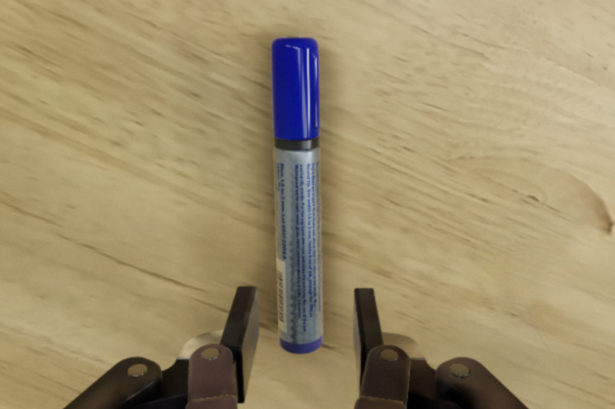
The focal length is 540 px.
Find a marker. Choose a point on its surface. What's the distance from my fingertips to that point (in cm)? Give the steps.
Where the fingertips would meet: pixel (305, 308), depth ~ 19.6 cm
Marker: pixel (300, 287), depth ~ 21.2 cm
Ahead = object depth - fingertip depth = 21.2 - 19.6 = 1.6 cm
Right of the fingertips ~ -0.2 cm
Down from the fingertips ~ -0.5 cm
Total distance = sqrt(ahead**2 + right**2 + down**2) = sqrt(1.6**2 + (-0.2)**2 + (-0.5)**2) = 1.7 cm
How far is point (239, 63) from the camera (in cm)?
20.5
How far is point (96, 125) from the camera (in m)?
0.212
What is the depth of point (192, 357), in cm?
14.8
